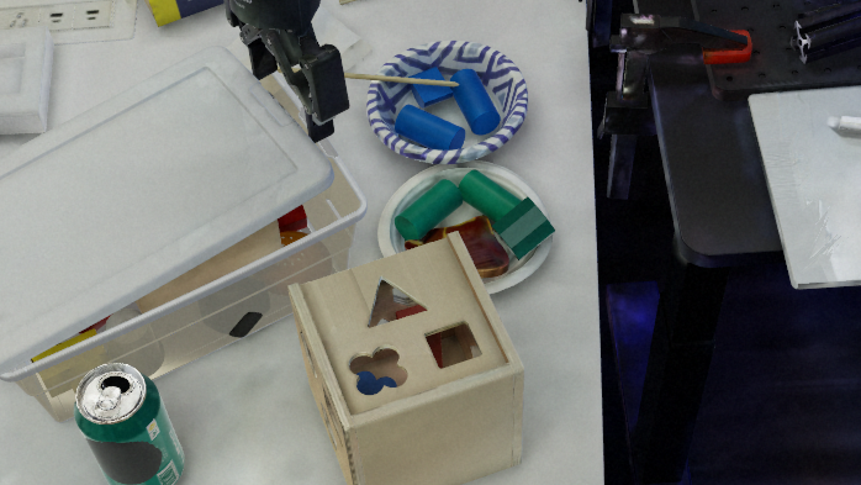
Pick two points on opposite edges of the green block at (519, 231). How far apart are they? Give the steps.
Physical size ≈ 4.2 cm
Endpoints: (504, 244), (542, 213)
Size in the image = √((542 - 504)² + (244 - 213)²) = 49 px
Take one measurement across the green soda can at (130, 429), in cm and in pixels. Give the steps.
Physical size ≈ 6.4 cm
Endpoints: (90, 447), (167, 414)
Size in the image = √((167 - 90)² + (447 - 414)²) = 84 px
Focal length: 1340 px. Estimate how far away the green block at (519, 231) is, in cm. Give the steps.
Depth = focal length × physical size / size in the image = 1340 × 4.2 / 49 = 114.9 cm
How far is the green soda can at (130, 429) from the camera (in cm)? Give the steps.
Depth = focal length × physical size / size in the image = 1340 × 6.4 / 84 = 102.1 cm
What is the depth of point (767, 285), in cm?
205.2
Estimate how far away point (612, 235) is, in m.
2.128
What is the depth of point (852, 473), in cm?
187.7
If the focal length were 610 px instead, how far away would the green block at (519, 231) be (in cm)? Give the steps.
Depth = focal length × physical size / size in the image = 610 × 4.2 / 49 = 52.3 cm
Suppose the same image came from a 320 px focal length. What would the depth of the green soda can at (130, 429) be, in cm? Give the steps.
Depth = focal length × physical size / size in the image = 320 × 6.4 / 84 = 24.4 cm
